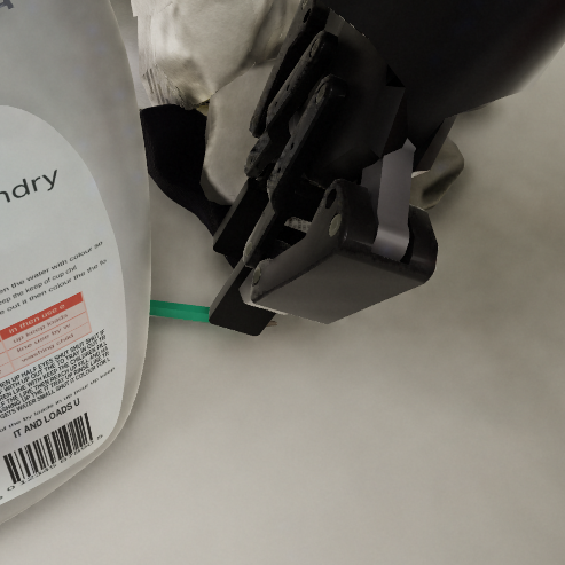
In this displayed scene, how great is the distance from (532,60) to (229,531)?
191 mm

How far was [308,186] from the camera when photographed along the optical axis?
0.21m

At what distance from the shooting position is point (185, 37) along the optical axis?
12.31 inches

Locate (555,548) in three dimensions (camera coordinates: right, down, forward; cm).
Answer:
(10.5, 10.2, 26.1)

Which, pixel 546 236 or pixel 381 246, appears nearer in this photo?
pixel 381 246

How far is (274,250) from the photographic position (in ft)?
0.70

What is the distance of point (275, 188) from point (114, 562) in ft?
0.48

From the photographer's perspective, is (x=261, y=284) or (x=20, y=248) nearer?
(x=20, y=248)

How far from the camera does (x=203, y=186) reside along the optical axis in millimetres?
335

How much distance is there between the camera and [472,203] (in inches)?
15.57

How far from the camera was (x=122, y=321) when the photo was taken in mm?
210

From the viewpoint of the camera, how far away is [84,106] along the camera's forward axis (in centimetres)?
15.4

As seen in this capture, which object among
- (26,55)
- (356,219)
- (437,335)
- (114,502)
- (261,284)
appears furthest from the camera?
(437,335)

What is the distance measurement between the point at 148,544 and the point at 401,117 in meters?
0.18

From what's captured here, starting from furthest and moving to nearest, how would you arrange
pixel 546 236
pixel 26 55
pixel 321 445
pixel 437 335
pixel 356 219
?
1. pixel 546 236
2. pixel 437 335
3. pixel 321 445
4. pixel 356 219
5. pixel 26 55

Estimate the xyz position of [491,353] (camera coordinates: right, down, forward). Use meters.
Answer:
(0.100, 0.034, 0.321)

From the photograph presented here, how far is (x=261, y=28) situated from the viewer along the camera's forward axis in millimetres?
322

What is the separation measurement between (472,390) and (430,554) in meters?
0.08

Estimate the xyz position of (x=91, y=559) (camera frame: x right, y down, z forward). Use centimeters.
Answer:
(-6.9, 10.0, 23.9)

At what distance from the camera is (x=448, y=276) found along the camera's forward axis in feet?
1.16

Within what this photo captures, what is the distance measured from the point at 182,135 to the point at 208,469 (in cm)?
18.1

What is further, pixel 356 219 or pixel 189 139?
pixel 189 139
